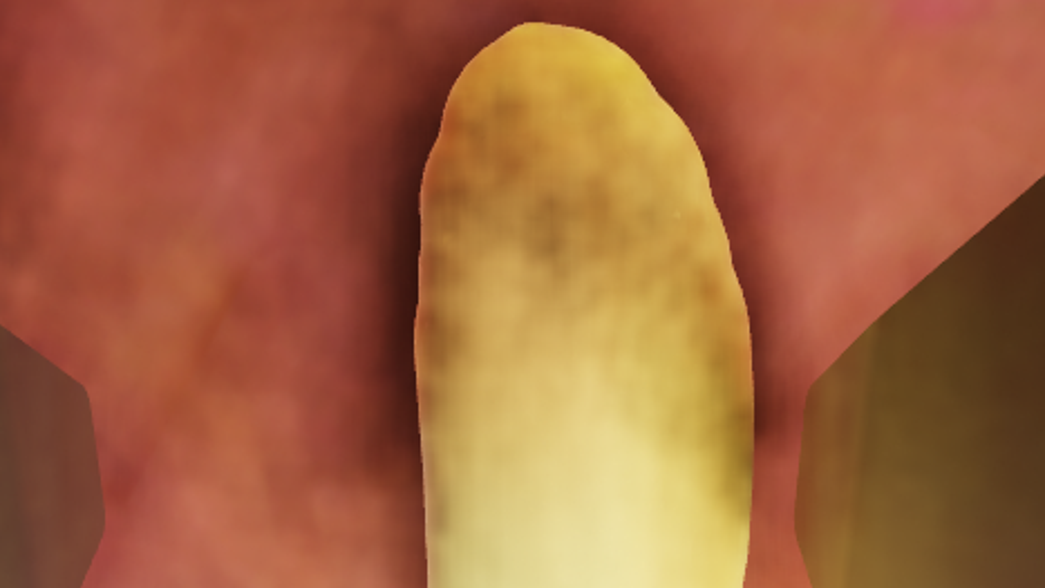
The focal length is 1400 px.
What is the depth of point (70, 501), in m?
0.091
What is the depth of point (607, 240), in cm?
8.4
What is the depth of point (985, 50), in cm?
9.5
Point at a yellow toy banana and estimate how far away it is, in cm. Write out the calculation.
Location: (542, 396)
Edges: (423, 454), (754, 436)
Span in the image = sqrt((754 - 423)^2 + (454 - 436)^2) = 331 px
Physical span ≈ 2.2 cm
Depth = focal length * physical span / span in the image = 1400 * 2.2 / 331 = 9.3 cm
